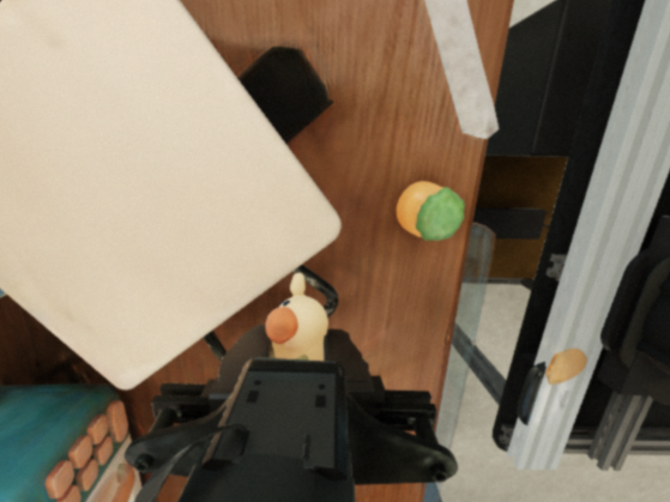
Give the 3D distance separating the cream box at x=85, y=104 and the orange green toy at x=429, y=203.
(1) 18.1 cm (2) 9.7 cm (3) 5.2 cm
(1) 18.1 cm
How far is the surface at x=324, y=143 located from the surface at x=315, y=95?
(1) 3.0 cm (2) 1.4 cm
(1) 3.0 cm
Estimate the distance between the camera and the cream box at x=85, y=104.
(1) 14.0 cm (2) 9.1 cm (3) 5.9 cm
(1) 14.0 cm
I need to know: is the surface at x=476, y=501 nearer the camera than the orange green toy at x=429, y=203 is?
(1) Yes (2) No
(2) No
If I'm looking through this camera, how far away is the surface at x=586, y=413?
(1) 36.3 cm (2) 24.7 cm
(1) 36.3 cm
